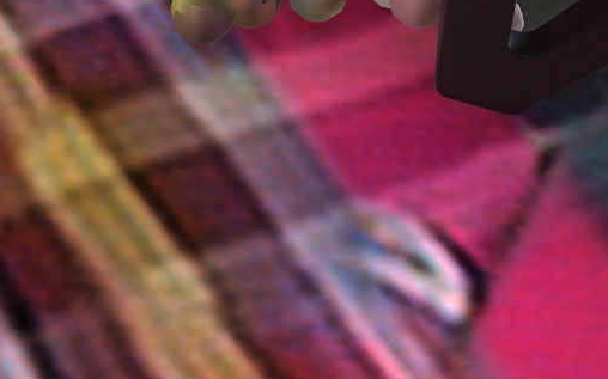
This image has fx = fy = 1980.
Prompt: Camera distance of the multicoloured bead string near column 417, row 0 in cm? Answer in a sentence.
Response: It's about 31.3 centimeters away.

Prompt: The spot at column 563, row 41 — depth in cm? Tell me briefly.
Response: 29.3 centimeters.

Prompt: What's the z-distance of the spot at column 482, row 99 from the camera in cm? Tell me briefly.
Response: Looks like 30.6 centimeters.

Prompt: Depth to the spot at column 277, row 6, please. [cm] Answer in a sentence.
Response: That's 31.3 centimeters.

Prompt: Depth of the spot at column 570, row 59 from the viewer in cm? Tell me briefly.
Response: Maybe 29.6 centimeters.

